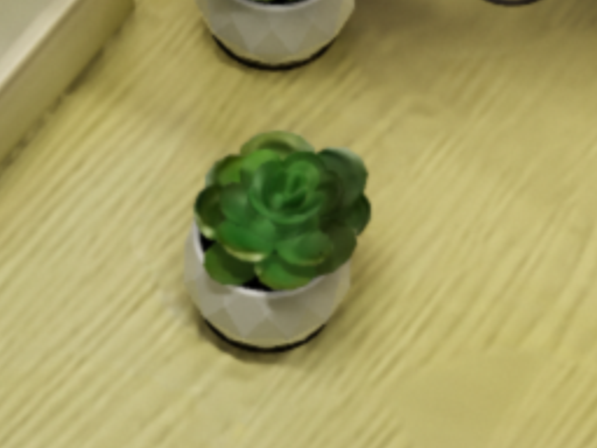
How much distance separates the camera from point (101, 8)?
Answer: ~1.52 m.
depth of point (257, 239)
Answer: ~1.43 m.
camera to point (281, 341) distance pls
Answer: ~1.46 m.
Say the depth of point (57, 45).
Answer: ~1.50 m.
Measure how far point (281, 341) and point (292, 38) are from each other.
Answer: ~0.13 m.
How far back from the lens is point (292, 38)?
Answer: ~1.52 m.
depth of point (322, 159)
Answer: ~1.45 m.
